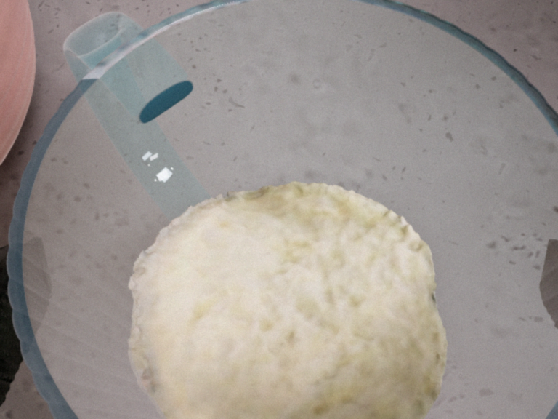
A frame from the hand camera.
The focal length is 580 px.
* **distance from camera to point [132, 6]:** 23.6cm.
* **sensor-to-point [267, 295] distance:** 13.2cm.
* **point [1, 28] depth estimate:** 14.8cm.
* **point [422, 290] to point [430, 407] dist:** 2.6cm.
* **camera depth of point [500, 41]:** 22.8cm.
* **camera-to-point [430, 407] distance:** 12.4cm.
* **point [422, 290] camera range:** 13.6cm.
